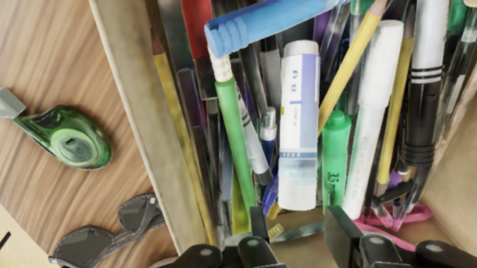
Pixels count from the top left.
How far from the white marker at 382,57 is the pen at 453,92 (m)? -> 0.061
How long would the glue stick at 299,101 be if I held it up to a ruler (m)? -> 0.097
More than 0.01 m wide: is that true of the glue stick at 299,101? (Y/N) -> Y
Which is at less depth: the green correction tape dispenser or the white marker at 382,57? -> white marker
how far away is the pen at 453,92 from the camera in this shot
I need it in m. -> 0.189
